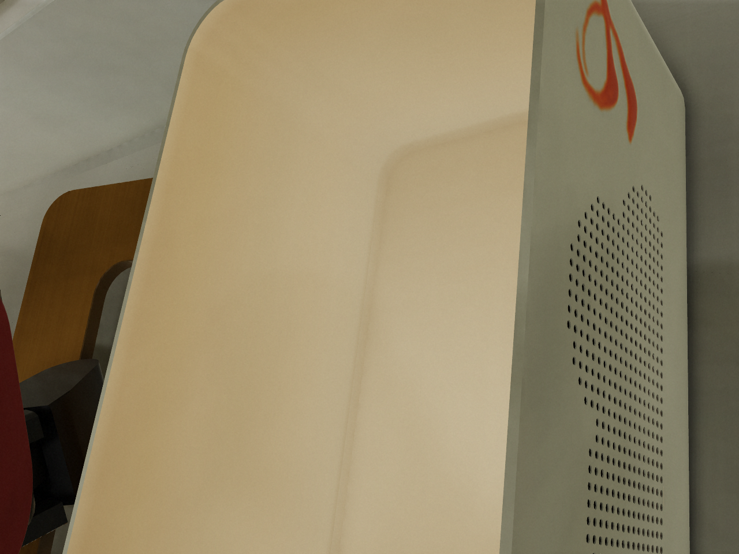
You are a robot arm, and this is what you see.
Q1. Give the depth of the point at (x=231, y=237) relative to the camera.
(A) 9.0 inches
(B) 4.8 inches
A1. (A)

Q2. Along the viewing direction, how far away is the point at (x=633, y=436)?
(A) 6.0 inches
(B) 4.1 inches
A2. (A)

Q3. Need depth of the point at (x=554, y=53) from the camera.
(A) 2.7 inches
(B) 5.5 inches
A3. (B)

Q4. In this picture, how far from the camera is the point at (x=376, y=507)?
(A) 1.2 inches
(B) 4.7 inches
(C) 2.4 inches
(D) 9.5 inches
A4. (D)

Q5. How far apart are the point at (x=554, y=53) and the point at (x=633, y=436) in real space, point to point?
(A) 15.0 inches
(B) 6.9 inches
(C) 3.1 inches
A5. (C)

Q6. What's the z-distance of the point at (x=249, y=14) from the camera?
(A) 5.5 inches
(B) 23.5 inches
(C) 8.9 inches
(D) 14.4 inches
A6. (C)

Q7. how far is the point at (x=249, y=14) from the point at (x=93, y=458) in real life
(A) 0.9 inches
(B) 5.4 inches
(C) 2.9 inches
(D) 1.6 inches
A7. (B)

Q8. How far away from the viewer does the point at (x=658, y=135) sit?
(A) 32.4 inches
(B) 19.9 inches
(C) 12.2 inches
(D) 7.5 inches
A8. (D)

